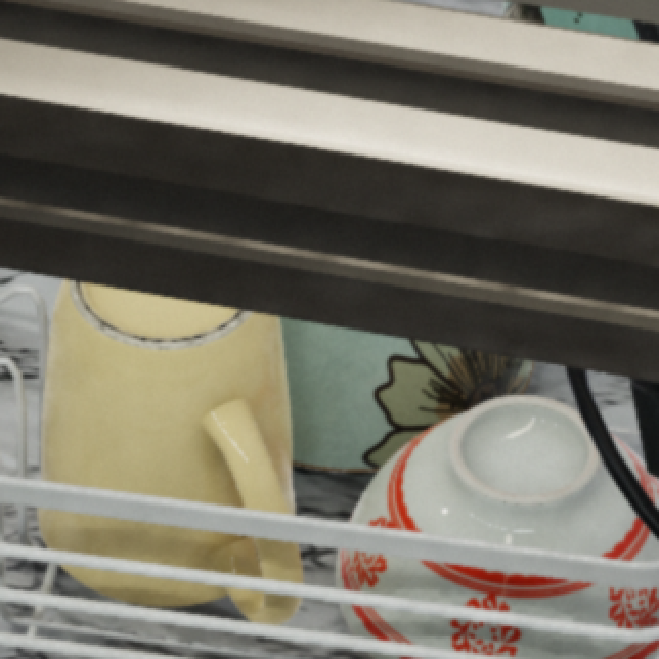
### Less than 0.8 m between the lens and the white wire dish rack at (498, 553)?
no

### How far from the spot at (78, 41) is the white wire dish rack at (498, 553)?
0.9 m

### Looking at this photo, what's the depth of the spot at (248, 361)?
1.5 m

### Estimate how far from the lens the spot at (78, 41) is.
0.6 m

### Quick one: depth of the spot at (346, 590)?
1.5 m

